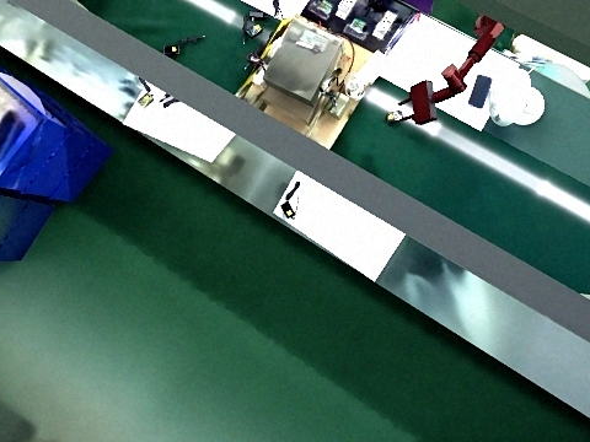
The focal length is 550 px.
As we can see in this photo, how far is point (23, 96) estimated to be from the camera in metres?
2.87

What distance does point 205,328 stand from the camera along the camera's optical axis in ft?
10.71

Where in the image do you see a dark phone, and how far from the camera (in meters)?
[483,90], 2.329 meters

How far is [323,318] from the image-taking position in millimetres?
3150

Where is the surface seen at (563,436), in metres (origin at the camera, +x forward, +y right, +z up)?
(2.869, 1.431, -1.150)

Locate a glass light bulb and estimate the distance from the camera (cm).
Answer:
(357, 87), 220.5 cm

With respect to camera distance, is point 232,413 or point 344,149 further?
point 232,413

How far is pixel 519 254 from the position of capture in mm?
2252

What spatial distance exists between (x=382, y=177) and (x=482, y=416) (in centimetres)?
152.1

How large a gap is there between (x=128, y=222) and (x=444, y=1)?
2321 mm

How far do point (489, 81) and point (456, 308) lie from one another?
983mm

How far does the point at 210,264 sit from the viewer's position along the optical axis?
10.820 feet

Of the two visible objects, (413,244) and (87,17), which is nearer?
(87,17)

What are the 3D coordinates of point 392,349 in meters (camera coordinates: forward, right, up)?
(3.066, 0.551, -0.724)

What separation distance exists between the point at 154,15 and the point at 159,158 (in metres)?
0.99

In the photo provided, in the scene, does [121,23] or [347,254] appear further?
[121,23]

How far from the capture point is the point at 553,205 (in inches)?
88.44

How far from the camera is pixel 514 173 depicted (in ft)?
7.50

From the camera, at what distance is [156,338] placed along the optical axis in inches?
130.41
